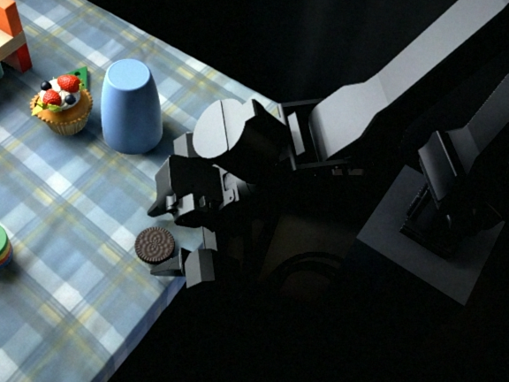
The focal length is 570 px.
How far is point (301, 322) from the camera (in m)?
1.394
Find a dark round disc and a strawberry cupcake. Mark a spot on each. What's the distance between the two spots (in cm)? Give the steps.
Dark round disc: pixel (151, 251), depth ≈ 63.4 cm
Strawberry cupcake: pixel (53, 105), depth ≈ 67.0 cm
Gap across the image ≈ 20.6 cm
Depth gap = 67.0 - 63.4 = 3.6 cm
Total distance = √(gap across the image² + depth gap²) = √(20.6² + 3.6²) = 20.9 cm
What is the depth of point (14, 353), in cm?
56.5
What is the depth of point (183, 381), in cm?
128.9
